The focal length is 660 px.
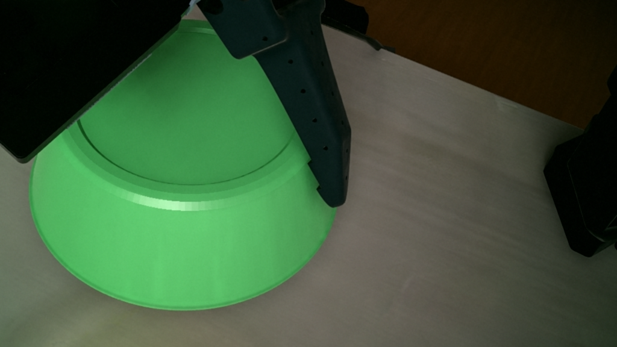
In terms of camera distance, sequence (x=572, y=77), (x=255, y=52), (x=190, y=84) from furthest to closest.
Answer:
(x=572, y=77) > (x=190, y=84) > (x=255, y=52)

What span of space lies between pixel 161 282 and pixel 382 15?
1.530 m

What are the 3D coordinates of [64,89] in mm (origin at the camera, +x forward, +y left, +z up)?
(142, 53, 18)

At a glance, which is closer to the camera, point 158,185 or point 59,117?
point 59,117

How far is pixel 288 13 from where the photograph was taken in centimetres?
19.0

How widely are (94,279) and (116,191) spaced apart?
38mm

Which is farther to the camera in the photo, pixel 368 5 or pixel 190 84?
pixel 368 5

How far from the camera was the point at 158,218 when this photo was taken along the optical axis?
19.5cm

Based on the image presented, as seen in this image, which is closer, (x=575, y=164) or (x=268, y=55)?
(x=268, y=55)

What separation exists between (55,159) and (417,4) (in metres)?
1.610

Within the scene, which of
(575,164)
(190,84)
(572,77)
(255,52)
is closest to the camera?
(255,52)

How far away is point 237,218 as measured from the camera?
0.200 metres

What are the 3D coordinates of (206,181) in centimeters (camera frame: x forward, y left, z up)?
(20.0, 3.1, -0.2)

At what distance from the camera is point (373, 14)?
5.428ft

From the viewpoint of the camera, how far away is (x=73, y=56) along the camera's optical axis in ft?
0.473

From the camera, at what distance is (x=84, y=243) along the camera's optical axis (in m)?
0.208

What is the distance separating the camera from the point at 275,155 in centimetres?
21.0

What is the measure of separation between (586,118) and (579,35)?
328mm

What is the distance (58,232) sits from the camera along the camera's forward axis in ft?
0.705

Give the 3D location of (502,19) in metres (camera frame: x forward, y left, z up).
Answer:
(1.719, -0.509, 0.403)

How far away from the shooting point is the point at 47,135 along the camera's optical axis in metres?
0.139

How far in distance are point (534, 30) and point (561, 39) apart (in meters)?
0.072

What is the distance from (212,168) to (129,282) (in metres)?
0.046
